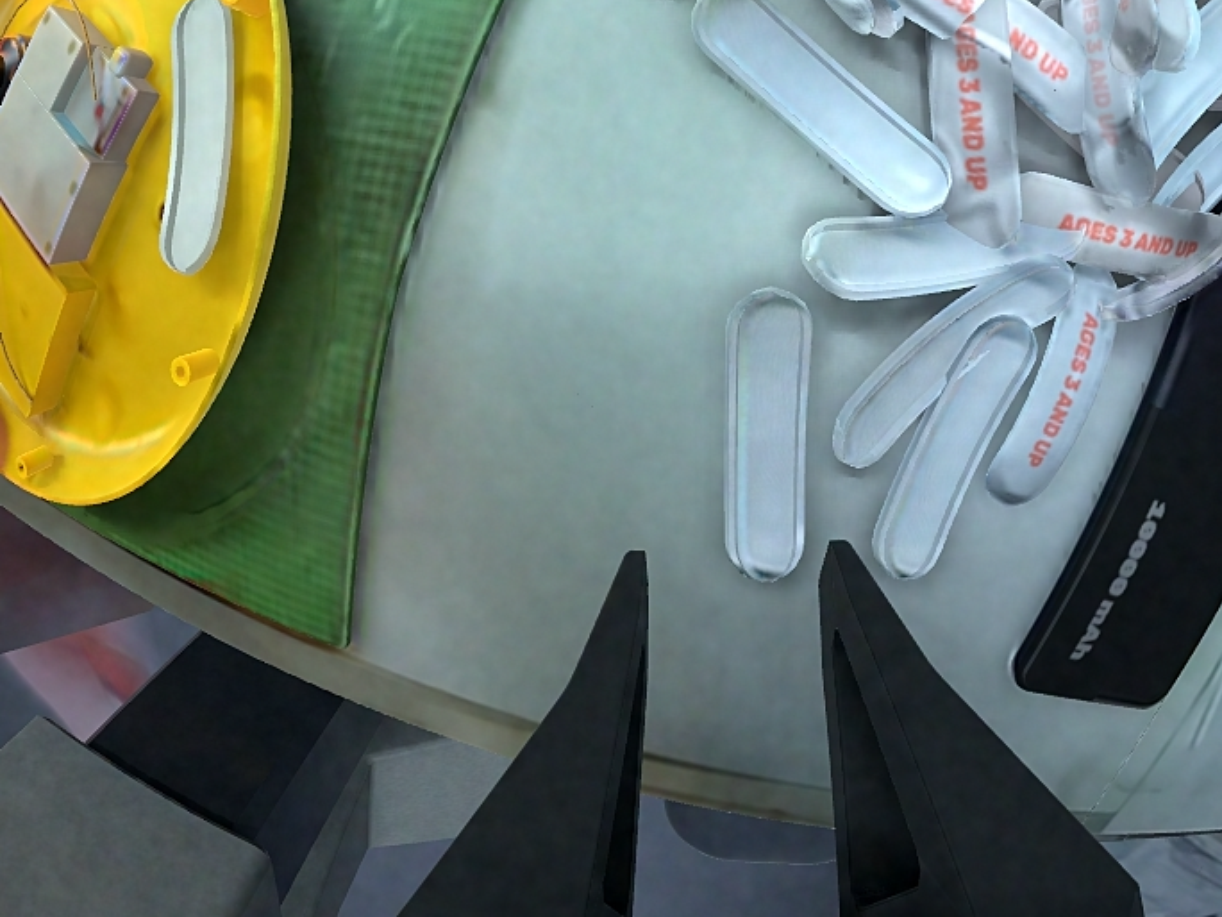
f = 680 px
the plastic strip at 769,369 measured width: 2.0 centimeters
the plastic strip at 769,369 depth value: 16.3 centimeters
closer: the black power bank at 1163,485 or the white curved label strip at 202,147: The white curved label strip
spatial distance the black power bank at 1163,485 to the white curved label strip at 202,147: 28.1 centimeters
